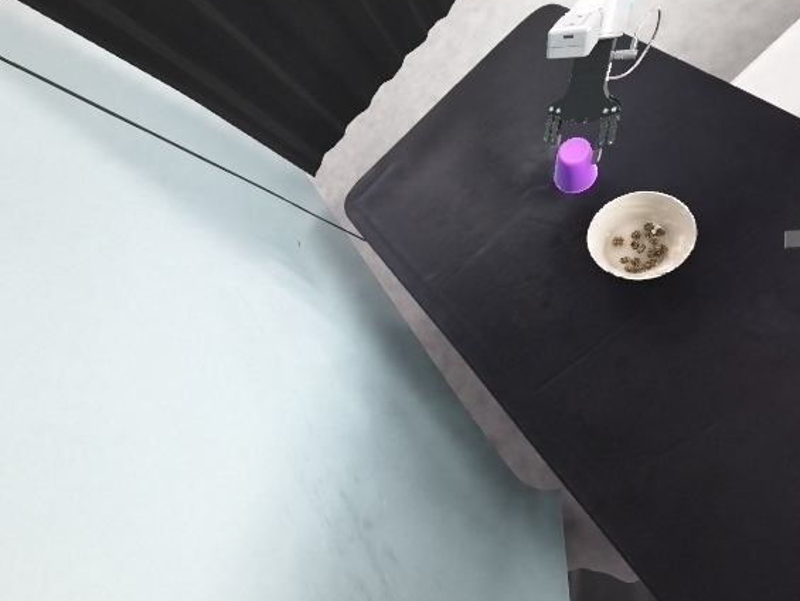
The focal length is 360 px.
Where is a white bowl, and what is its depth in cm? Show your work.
Location: (678, 244)
Endpoints: (642, 191), (642, 278)
Span in the image = 278 - 191 = 87 px
Actual span ≈ 13.0 cm
Distance = focal length · actual span / span in the image = 360 · 13.0 / 87 = 53.8 cm
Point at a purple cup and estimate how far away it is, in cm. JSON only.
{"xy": [574, 173], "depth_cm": 55.2}
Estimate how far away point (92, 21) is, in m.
1.046
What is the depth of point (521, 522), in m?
1.031
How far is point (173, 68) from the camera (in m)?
1.271
